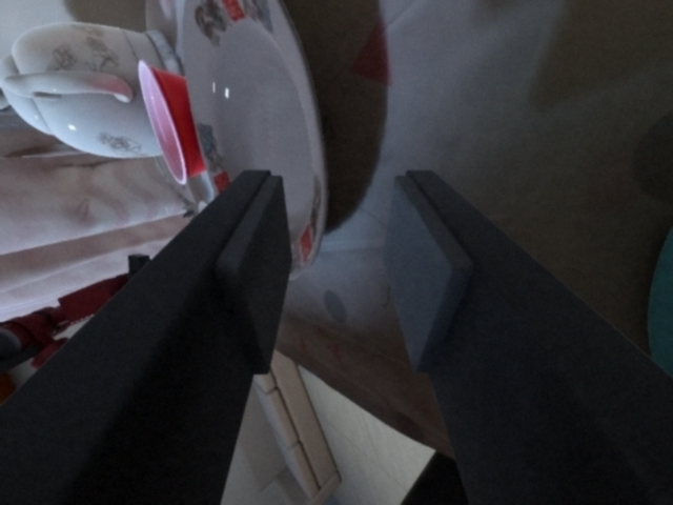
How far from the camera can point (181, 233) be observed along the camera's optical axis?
37mm

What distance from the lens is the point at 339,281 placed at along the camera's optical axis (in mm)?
209

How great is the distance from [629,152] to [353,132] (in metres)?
0.11

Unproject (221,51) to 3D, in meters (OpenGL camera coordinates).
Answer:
(-0.084, 0.147, -0.182)

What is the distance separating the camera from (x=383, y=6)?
4.22 inches

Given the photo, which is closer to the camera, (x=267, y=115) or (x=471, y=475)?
(x=471, y=475)

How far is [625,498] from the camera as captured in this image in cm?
1.6

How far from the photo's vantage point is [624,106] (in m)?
0.07

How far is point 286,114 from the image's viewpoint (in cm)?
17.6

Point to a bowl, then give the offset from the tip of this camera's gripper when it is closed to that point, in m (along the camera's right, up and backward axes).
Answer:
[164, 99], offset (-0.153, 0.128, -0.153)

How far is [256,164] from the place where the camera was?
240 millimetres

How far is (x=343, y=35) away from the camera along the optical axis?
0.13 meters

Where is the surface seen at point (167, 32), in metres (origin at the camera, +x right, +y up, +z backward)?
(-0.212, 0.277, -0.314)

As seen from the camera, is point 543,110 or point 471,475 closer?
point 471,475

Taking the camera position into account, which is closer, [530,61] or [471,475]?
[471,475]

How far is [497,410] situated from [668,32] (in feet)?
0.33

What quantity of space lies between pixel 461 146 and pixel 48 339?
67.1 cm
